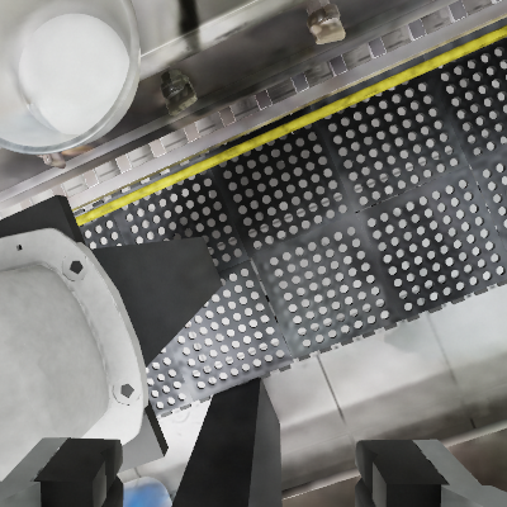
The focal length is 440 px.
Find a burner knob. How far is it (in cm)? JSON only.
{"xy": [321, 19], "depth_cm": 45.4}
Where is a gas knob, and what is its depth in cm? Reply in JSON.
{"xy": [175, 91], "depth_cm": 48.1}
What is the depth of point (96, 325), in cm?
26.0
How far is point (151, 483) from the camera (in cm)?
119.8
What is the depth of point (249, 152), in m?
1.158
